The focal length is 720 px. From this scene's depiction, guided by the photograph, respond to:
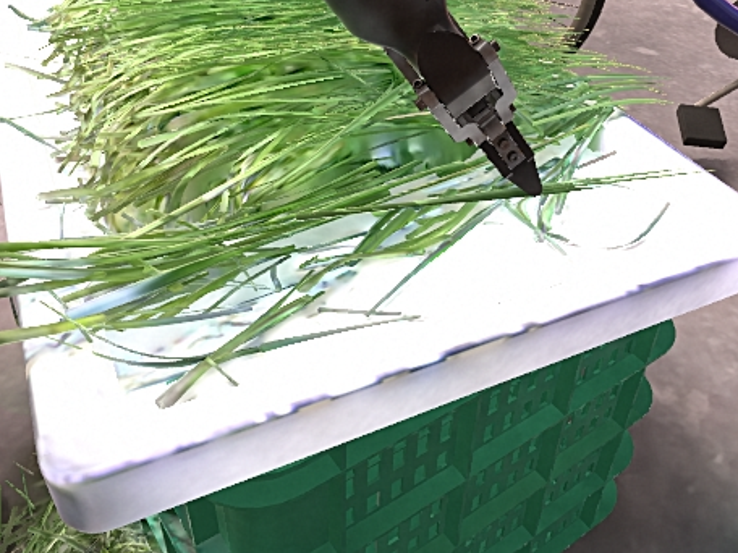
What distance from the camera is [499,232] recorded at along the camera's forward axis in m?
0.49

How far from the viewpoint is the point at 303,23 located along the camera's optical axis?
1.829ft

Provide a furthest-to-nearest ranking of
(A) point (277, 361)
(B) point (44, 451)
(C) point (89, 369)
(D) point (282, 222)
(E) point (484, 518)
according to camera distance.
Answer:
(E) point (484, 518) > (D) point (282, 222) > (A) point (277, 361) > (C) point (89, 369) > (B) point (44, 451)

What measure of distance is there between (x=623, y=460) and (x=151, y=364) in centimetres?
49.6

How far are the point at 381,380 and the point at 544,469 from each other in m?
0.29

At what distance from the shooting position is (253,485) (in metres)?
0.40

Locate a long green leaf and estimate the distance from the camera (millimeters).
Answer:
(138, 290), 399 millimeters

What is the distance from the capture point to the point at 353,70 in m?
0.54

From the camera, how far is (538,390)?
52.1 cm

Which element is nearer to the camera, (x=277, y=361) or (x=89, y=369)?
(x=89, y=369)

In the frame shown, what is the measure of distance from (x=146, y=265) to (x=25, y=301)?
0.06m

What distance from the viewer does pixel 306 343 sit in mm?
410

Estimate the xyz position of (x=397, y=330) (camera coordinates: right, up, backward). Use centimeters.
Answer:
(1.9, -3.0, -41.8)

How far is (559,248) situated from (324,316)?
16.4 cm

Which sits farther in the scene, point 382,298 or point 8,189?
point 8,189

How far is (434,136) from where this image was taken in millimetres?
546

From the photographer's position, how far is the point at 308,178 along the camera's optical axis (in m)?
0.50

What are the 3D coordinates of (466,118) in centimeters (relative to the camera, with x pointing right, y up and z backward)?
(4.5, 7.1, -32.1)
